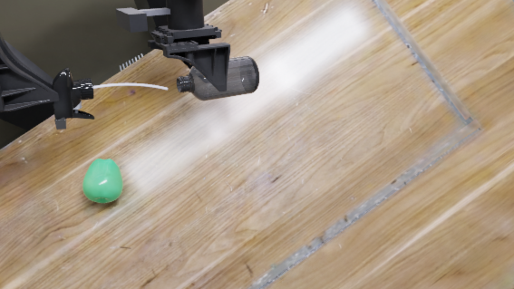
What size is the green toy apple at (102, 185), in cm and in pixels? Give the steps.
Actual span ≈ 7.6 cm
Endpoints: (102, 159), (102, 202)
Span in pixels = 202 - 159 = 43 px
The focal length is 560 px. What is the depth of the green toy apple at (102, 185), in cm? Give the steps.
Depth = focal length × actual span / span in pixels = 560 × 7.6 / 43 = 99.0 cm
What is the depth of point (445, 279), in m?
1.000
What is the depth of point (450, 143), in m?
1.036
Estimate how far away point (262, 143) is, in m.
1.030
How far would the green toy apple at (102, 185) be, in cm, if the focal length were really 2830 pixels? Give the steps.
Depth = focal length × actual span / span in pixels = 2830 × 7.6 / 43 = 500.2 cm
